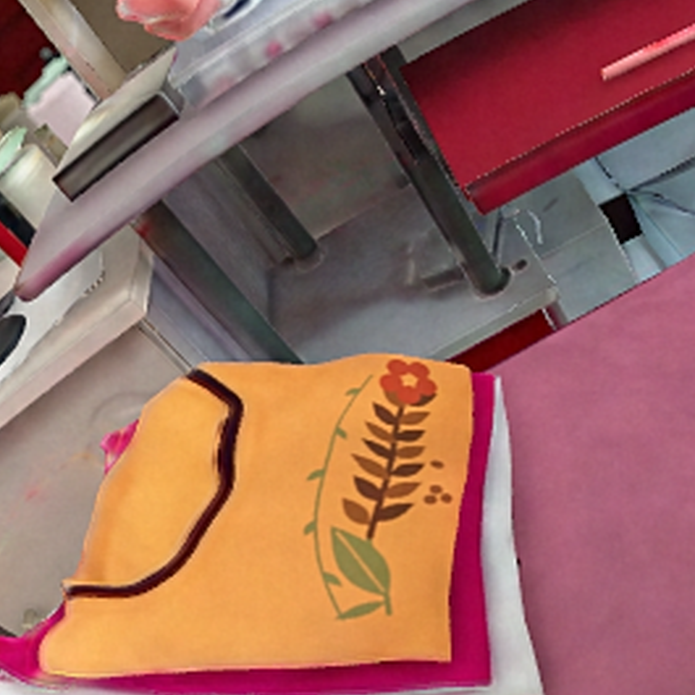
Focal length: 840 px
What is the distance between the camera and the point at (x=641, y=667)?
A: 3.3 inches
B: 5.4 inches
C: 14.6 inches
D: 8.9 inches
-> C
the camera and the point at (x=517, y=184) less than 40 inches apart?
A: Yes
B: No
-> A
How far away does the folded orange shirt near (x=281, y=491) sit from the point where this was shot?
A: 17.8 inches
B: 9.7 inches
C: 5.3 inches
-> A
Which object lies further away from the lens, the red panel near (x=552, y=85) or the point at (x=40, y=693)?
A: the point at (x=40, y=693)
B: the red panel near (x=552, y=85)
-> B
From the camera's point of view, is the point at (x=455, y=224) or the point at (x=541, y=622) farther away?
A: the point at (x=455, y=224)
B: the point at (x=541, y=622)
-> A
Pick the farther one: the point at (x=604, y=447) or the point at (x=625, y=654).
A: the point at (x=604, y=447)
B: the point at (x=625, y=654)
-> A
